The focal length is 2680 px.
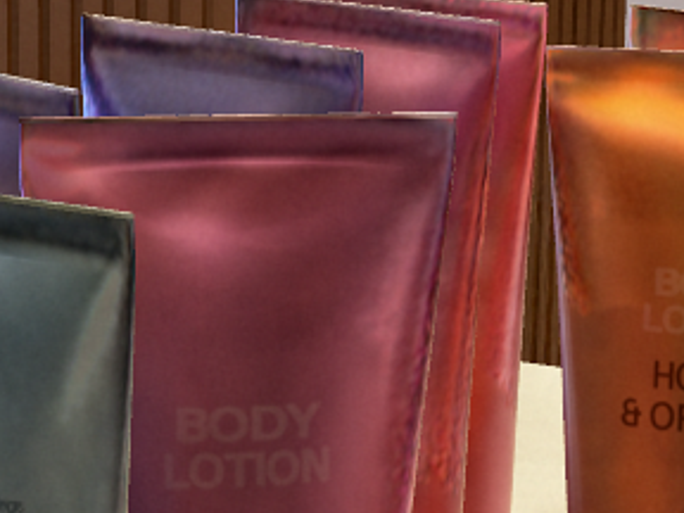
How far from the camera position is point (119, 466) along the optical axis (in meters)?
0.39

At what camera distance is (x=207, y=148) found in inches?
17.40

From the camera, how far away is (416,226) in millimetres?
450

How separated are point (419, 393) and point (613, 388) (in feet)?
0.36

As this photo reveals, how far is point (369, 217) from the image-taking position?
0.45 meters

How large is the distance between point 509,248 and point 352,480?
0.641ft

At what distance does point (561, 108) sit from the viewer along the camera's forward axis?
0.56 m

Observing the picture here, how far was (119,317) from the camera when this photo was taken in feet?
1.26

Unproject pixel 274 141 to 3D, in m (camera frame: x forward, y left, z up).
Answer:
(0.444, 0.011, 0.019)

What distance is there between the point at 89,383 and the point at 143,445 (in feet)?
0.17

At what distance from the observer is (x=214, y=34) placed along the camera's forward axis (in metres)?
0.56

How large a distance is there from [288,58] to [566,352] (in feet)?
0.28

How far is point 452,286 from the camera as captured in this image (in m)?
0.59

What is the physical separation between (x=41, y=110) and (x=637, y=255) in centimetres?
13.8

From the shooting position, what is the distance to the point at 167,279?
43.7 cm

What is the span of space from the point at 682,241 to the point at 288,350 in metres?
0.14

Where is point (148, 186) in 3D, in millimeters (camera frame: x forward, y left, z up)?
(439, 32, 11)

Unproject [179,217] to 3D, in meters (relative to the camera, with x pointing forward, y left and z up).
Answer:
(0.439, 0.027, 0.006)
